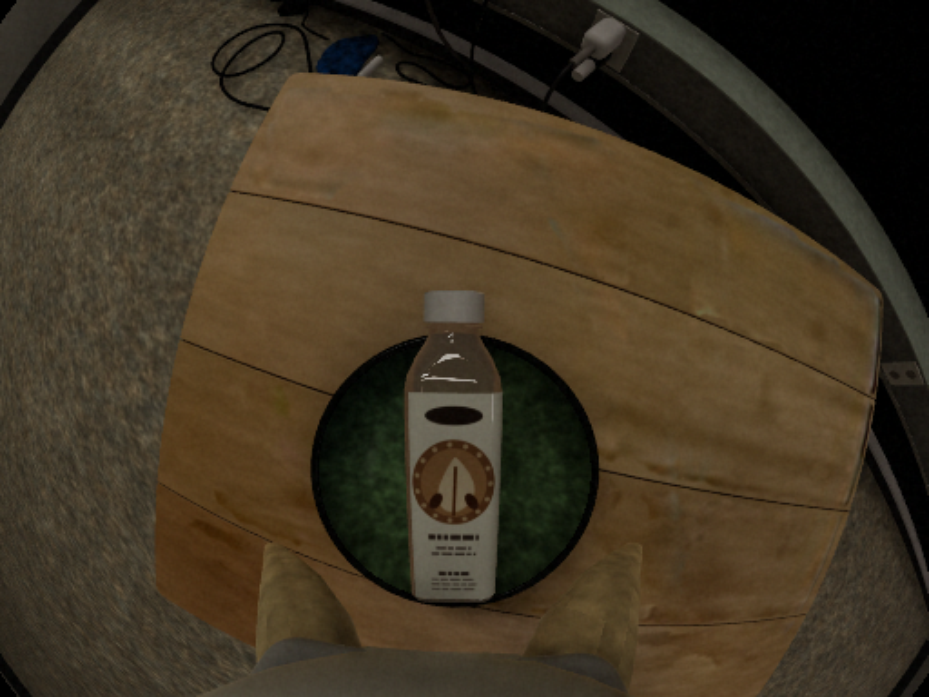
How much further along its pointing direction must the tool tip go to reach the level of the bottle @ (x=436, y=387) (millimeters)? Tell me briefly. About 48 mm along the axis.
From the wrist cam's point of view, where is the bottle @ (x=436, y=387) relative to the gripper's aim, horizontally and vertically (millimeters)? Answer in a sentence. Slide 10 mm left and 70 mm up.
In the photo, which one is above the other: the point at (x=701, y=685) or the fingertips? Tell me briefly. The fingertips appear above the point at (x=701, y=685) in the photo.
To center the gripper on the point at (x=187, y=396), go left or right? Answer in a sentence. Pretty sure it's left.
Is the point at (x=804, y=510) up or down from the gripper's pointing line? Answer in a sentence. Go down.
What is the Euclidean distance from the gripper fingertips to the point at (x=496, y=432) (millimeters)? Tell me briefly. 71 mm from the fingertips.
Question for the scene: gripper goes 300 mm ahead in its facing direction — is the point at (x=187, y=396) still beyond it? No.
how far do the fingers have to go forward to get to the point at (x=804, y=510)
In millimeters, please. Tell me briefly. Estimated 141 mm.
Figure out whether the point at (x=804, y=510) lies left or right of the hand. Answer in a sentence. I'd say right.
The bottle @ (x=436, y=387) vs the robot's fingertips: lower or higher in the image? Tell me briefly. In the image, the bottle @ (x=436, y=387) appears higher than the robot's fingertips.
